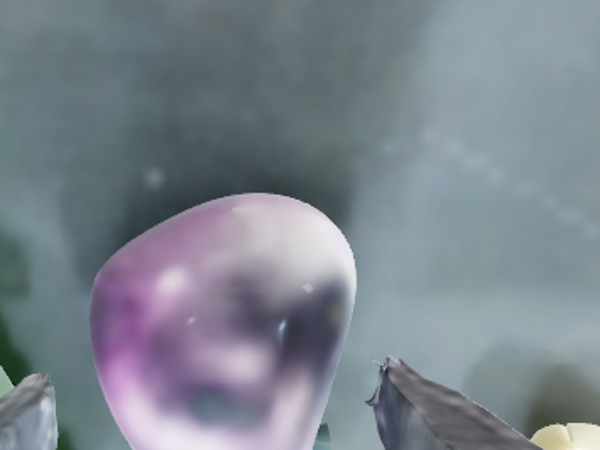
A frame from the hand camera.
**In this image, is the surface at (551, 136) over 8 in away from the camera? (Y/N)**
N

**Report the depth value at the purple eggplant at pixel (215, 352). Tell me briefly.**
3.0 in, roughly.

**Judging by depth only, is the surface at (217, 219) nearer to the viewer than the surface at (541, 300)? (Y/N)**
Y

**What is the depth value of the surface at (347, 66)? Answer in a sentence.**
It's about 3.7 in away.

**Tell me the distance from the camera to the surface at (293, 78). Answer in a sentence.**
The camera is 3.7 in from the surface at (293, 78).

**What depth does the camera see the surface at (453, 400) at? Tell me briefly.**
Around 3.4 in.

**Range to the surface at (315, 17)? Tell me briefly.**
Maybe 3.5 in.

